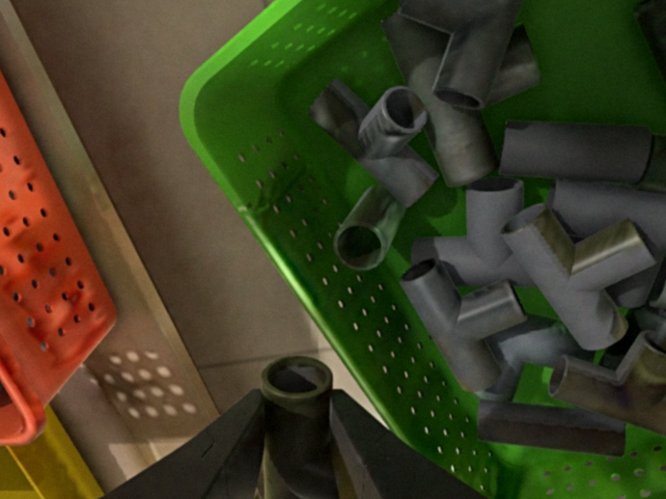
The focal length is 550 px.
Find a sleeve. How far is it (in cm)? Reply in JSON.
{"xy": [622, 158], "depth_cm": 21.9}
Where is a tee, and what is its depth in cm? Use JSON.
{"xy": [631, 403], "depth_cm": 24.4}
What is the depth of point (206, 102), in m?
0.218
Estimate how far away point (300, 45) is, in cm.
23.2
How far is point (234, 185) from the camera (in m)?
0.226
